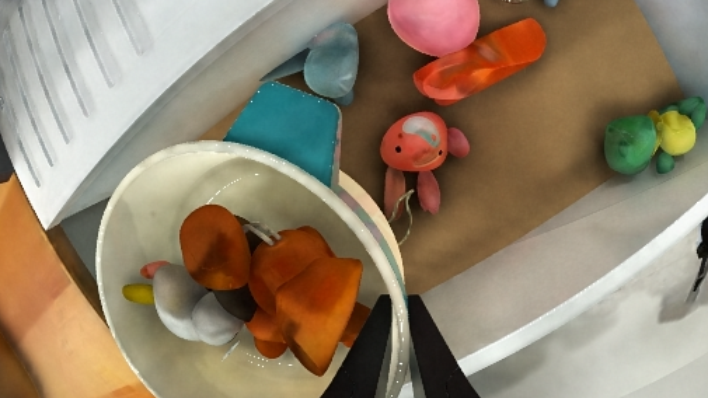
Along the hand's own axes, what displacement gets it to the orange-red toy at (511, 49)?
5.6cm to the right / 6.9cm up / 9.2cm forward
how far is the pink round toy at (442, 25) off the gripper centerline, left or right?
1.9cm to the right
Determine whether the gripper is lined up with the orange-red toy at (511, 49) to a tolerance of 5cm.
Nope
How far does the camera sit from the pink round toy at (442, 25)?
14.8cm
